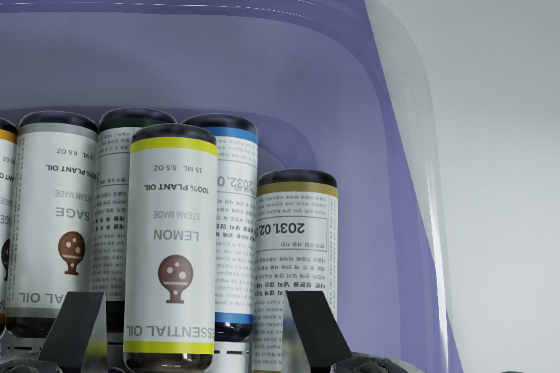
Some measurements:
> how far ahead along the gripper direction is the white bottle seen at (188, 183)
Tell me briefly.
About 2.1 inches.
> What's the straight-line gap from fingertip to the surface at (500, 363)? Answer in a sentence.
I'd put it at 5.2 inches.
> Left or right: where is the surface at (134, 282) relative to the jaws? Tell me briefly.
My answer: left.
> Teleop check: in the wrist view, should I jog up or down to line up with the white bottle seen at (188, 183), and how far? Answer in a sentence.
Shift 0.7 inches up to line up.
